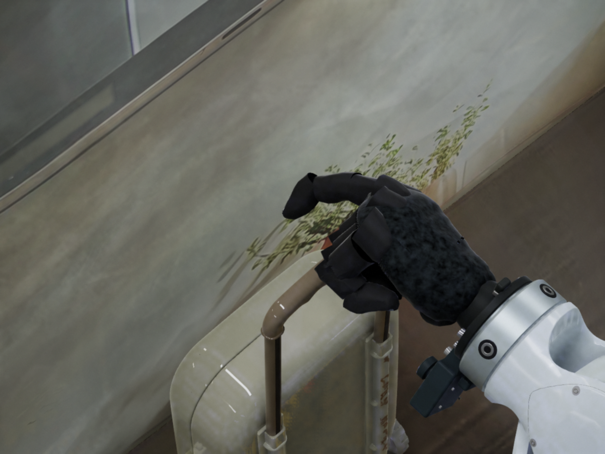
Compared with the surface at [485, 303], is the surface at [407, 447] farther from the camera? Yes.
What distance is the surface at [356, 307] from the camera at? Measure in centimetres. It's about 123 cm away.
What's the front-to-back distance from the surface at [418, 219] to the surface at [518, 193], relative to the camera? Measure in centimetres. About 64 cm further away.
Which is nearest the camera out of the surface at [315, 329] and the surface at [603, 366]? Closer: the surface at [603, 366]
